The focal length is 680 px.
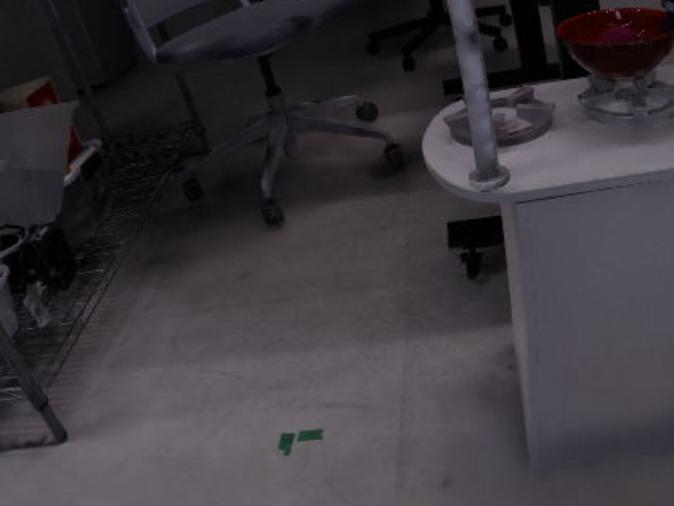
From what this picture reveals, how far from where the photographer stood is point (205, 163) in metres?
1.936

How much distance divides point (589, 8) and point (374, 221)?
737 mm

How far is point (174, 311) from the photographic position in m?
1.472

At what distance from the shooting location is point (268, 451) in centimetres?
104.8

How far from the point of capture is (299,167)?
1.991m

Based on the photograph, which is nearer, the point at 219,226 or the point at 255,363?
the point at 255,363

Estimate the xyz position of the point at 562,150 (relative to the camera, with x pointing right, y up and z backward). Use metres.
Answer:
(0.255, 0.111, -0.731)

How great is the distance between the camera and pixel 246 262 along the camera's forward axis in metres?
1.586

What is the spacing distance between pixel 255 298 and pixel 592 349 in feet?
2.692

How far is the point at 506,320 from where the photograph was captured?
3.910 feet

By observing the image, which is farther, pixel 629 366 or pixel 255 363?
pixel 255 363

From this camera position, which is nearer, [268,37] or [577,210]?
[577,210]

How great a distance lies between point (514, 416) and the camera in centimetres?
99.6

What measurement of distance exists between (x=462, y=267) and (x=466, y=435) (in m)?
0.409

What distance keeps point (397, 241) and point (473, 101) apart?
85.9 cm

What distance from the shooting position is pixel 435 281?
134.6 cm

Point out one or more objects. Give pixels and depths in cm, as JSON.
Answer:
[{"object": "red bowl", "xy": [660, 43], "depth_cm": 68.1}]

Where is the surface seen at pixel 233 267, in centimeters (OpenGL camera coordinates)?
(-24.1, -3.3, -158.0)
